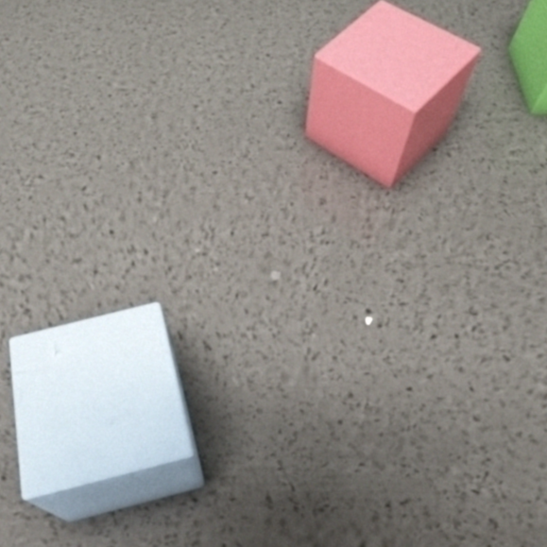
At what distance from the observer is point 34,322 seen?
26.5 centimetres

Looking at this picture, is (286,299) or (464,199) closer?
(286,299)

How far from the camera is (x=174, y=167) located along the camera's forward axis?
0.31 metres

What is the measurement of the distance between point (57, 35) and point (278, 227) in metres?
0.20

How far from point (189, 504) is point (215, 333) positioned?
7.3 cm

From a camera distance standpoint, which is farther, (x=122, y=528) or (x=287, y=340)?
(x=287, y=340)

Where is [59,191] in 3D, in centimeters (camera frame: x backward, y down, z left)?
(-30.2, -4.3, 11.3)

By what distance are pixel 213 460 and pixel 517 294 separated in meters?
0.15

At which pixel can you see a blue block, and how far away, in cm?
(103, 411), 19.1 cm

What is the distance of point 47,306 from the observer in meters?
0.27

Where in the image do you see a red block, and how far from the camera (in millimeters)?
[398,111], 269 millimeters

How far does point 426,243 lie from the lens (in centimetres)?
29.5

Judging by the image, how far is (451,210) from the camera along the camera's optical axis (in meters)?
0.30

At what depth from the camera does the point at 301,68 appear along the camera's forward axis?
0.35 meters

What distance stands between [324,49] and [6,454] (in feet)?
0.75

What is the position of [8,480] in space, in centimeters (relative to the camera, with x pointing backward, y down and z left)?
(-23.1, 8.4, 10.8)

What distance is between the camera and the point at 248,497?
0.768ft

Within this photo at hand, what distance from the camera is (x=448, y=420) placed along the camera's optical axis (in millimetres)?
253

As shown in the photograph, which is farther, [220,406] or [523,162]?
[523,162]
